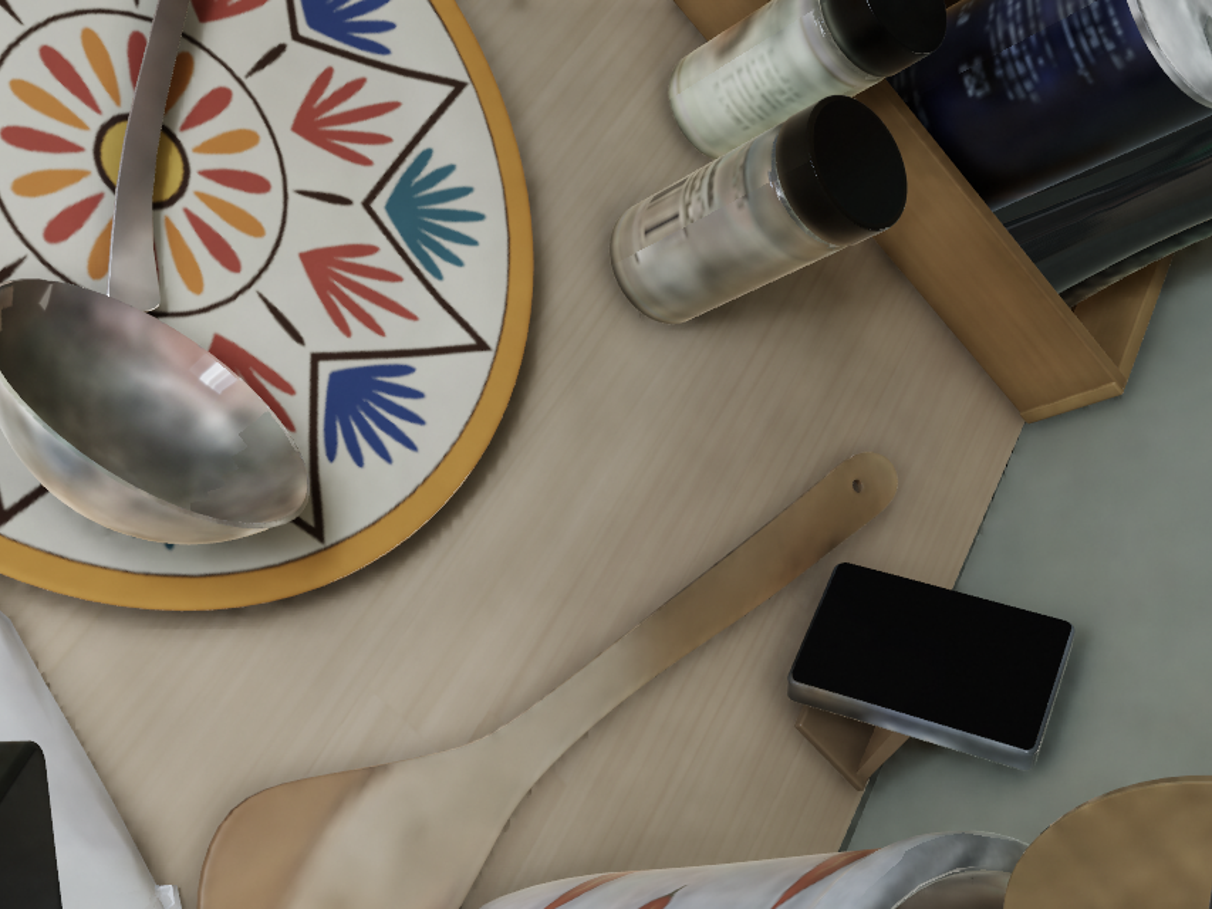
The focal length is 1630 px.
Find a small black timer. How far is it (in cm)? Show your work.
Position in the image: (937, 675)
Edge pixels: (794, 660), (1046, 728)
Size in pixels = sqrt((1046 - 794)**2 + (728 - 660)**2) = 261 px
Actual size ~ 9.0 cm
Distance = focal length * actual size / size in pixels = 1630 * 9.0 / 261 = 56.2 cm
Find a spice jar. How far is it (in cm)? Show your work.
Position in the image: (705, 237)
Edge pixels: (617, 282), (896, 143)
Size in pixels = sqrt((896 - 617)**2 + (282 - 143)**2) = 312 px
Actual size ~ 11.1 cm
Distance = focal length * actual size / size in pixels = 1630 * 11.1 / 312 = 58.0 cm
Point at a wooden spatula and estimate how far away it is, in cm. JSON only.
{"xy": [407, 859], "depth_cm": 47.9}
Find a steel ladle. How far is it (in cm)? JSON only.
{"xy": [100, 415], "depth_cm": 44.8}
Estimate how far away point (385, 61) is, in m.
0.542
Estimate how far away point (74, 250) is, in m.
0.459
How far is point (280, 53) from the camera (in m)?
0.520
